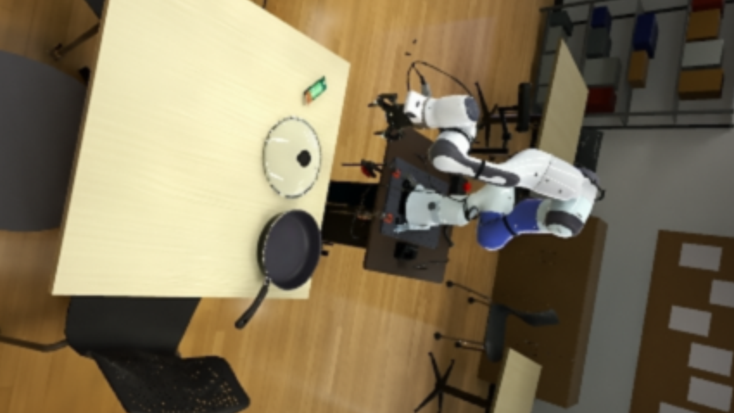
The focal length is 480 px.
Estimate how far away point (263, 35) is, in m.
1.512
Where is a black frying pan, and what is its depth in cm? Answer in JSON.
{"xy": [287, 254], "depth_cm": 169.9}
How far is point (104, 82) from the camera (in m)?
1.171
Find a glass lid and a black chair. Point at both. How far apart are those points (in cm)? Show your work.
Glass lid: pixel (284, 170), depth ≈ 159.8 cm
Black chair: pixel (95, 330), depth ≈ 152.7 cm
Difference across the image ≈ 78.3 cm
Depth difference = 159.8 - 152.7 = 7.1 cm
Total distance = √(difference across the image² + depth difference²) = √(78.3² + 7.1²) = 78.6 cm
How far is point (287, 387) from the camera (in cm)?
283.9
